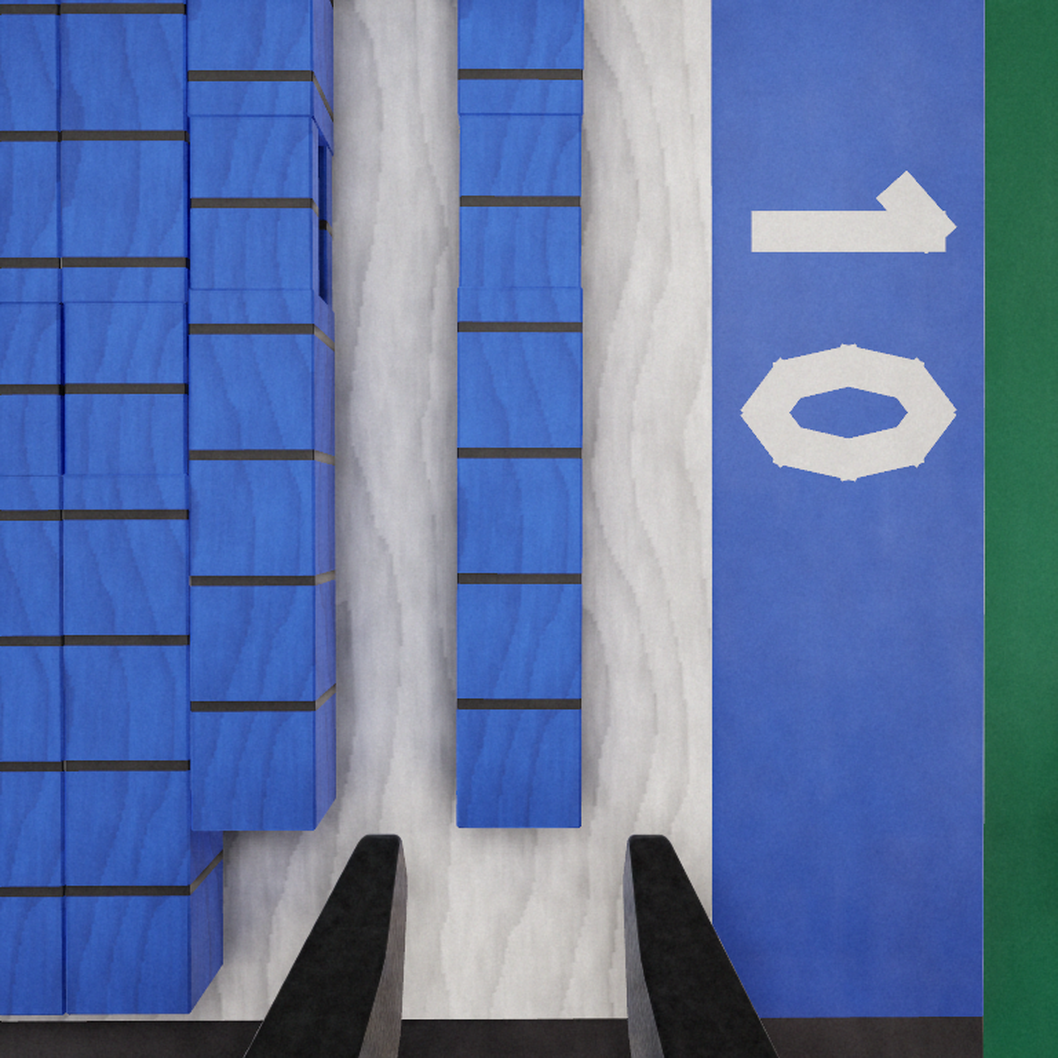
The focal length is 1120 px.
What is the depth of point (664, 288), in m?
0.139
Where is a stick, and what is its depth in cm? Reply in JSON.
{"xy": [510, 212], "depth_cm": 12.5}
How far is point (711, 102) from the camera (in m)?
0.139
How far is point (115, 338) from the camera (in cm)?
12.5
